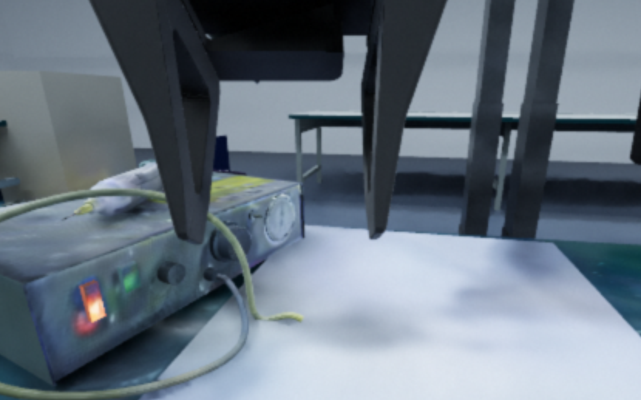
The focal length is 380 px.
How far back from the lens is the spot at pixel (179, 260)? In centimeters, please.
25.2 cm.

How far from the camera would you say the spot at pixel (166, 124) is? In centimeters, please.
10.5 cm.

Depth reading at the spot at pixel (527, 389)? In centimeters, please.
17.3 cm.

